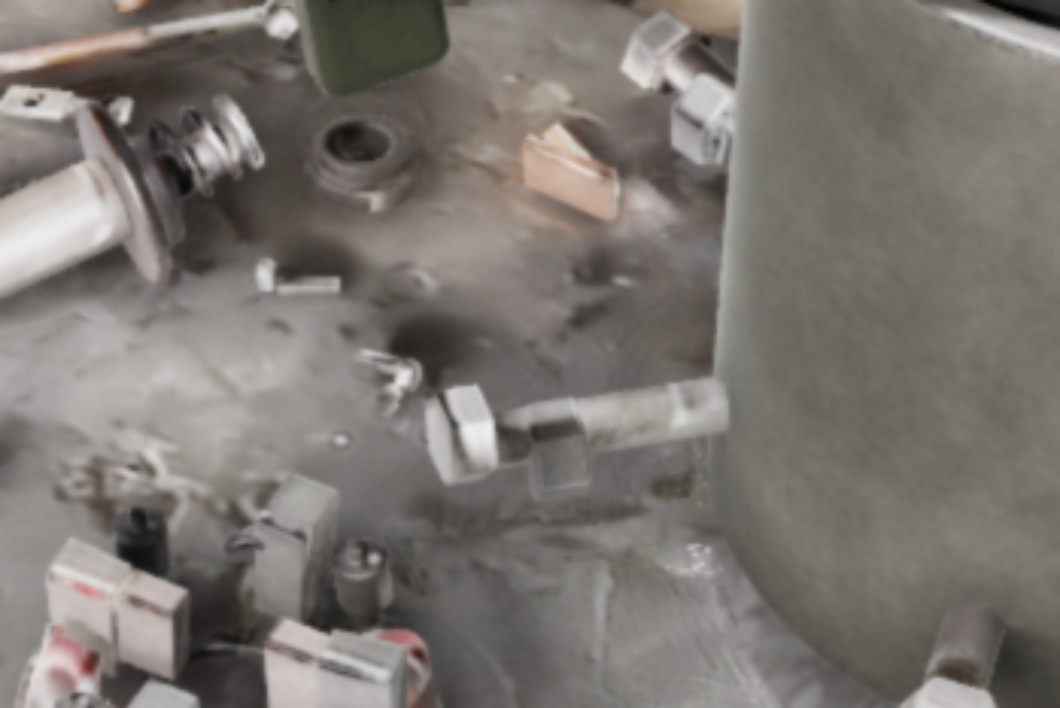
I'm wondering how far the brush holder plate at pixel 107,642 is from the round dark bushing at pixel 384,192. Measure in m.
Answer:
0.143
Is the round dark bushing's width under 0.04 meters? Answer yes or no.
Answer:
yes
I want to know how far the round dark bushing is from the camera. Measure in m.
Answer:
0.773
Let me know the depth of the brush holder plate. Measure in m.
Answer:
0.662
